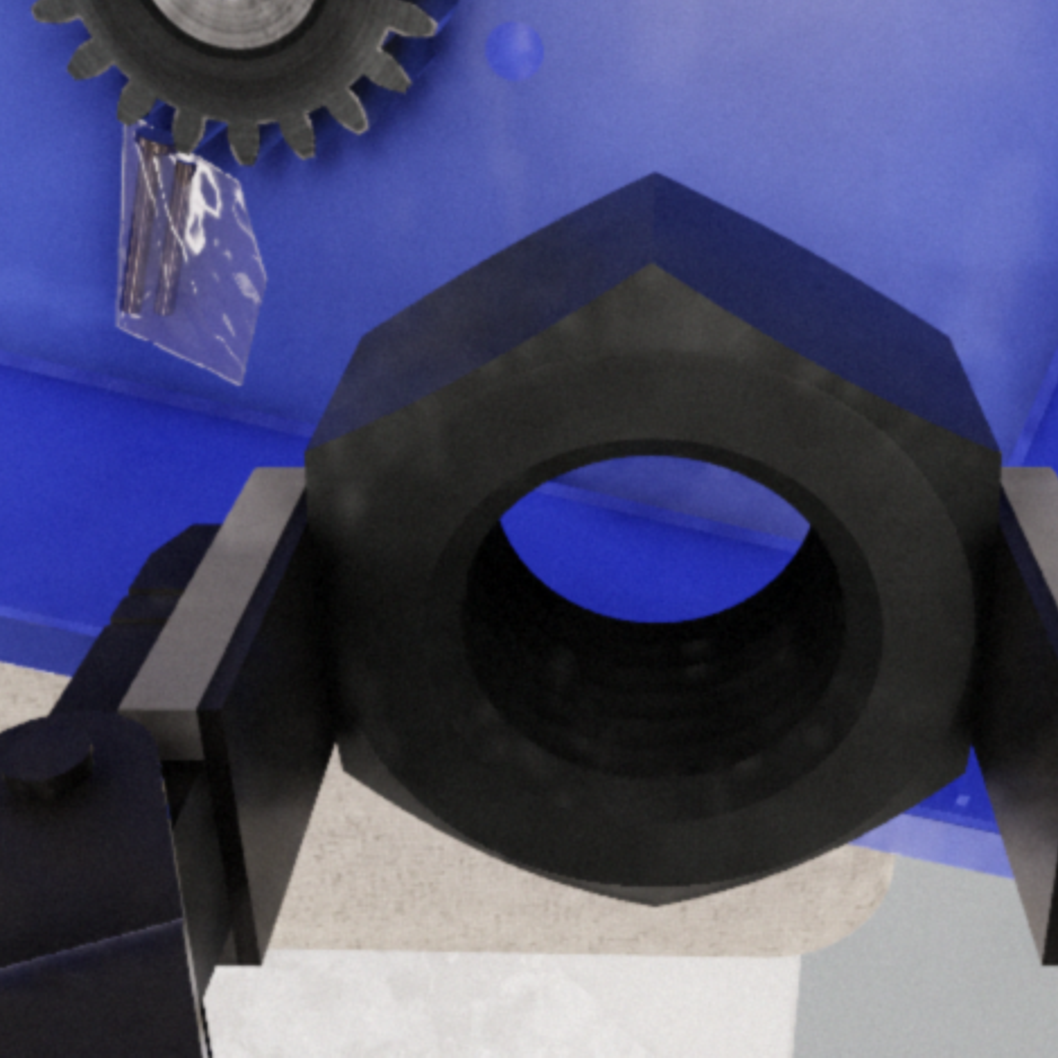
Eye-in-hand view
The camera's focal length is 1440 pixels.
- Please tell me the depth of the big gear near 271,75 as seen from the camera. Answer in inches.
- around 6.8 inches
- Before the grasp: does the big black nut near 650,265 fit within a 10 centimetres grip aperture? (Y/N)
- Y
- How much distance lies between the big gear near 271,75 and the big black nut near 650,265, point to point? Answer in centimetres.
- around 8.7 centimetres
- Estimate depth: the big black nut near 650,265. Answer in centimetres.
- around 10.6 centimetres
